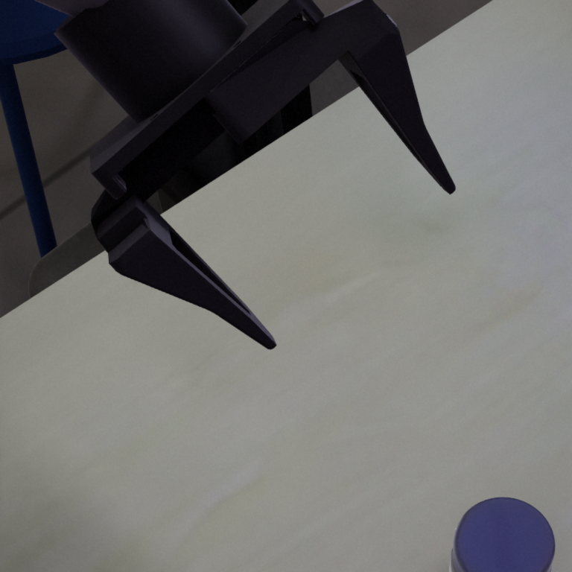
The camera is separated from the spot at (299, 109) by 153.6 centimeters.
The camera is separated from the spot at (386, 51) by 58.8 centimeters.
The camera is separated from the spot at (187, 183) by 166.1 centimeters.
The camera is separated from the spot at (101, 233) by 61.6 centimeters.
The camera is separated from the spot at (488, 503) by 85.1 centimeters.
The camera is separated from the spot at (93, 143) by 205.7 centimeters.
